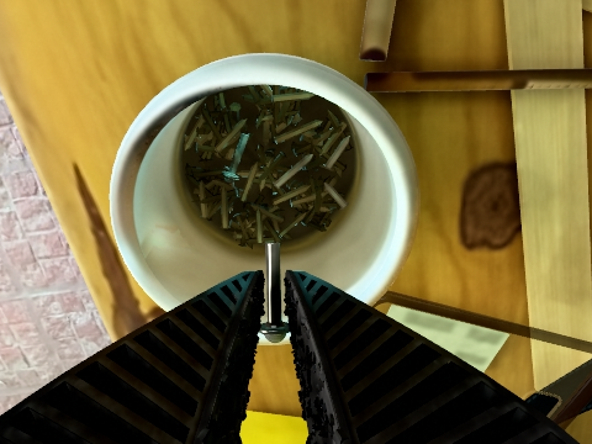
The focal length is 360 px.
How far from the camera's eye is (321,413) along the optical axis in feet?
0.166

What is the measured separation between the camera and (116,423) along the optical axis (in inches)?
1.70

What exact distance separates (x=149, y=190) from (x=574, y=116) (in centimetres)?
19.8

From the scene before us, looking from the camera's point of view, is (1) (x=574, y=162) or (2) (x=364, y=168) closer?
(2) (x=364, y=168)

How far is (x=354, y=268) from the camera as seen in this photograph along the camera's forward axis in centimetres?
13.6

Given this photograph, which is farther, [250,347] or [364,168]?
[364,168]

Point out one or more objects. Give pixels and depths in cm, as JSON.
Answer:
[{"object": "thin dark rod", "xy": [405, 80], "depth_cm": 16.2}, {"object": "clear phone case", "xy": [574, 358], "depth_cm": 24.1}, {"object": "small silver screw", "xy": [271, 250], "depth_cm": 8.1}, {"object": "thin scrap strip", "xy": [565, 263], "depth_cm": 21.4}]

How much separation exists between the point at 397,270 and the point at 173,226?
8.9cm

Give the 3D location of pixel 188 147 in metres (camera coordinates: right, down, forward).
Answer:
(-0.049, -0.034, 0.160)

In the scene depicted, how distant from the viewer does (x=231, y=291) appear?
0.065m

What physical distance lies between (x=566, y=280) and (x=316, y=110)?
0.178 meters

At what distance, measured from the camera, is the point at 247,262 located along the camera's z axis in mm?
172

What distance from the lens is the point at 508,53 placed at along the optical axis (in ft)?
0.558

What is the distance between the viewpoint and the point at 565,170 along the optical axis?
0.192 metres

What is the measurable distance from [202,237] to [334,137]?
0.252 ft

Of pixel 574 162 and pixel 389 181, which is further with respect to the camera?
pixel 574 162

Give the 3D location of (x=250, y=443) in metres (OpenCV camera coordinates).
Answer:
(-0.029, 0.141, 0.228)

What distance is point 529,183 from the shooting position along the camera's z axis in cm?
19.3
